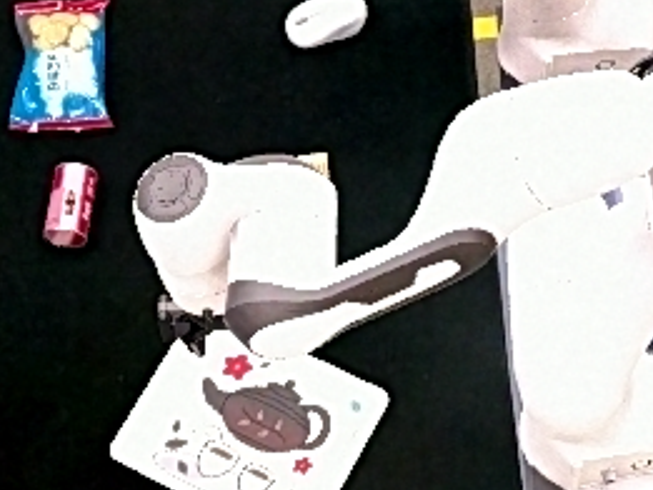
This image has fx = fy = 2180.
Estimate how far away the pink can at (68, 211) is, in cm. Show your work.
True span: about 10.3 cm
Edge pixels: (63, 247), (77, 162)
Span in pixels = sqrt((77 - 63)^2 + (247 - 162)^2) = 86 px
Depth = focal length * true span / span in pixels = 2180 * 10.3 / 86 = 261.1 cm
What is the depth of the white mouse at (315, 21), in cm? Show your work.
True span: about 10.5 cm
Edge pixels: (285, 29), (365, 8)
Span in pixels = sqrt((365 - 285)^2 + (29 - 8)^2) = 83 px
Depth = focal length * true span / span in pixels = 2180 * 10.5 / 83 = 275.8 cm
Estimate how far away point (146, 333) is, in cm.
256.6
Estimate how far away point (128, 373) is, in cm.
254.1
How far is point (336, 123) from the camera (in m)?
2.687
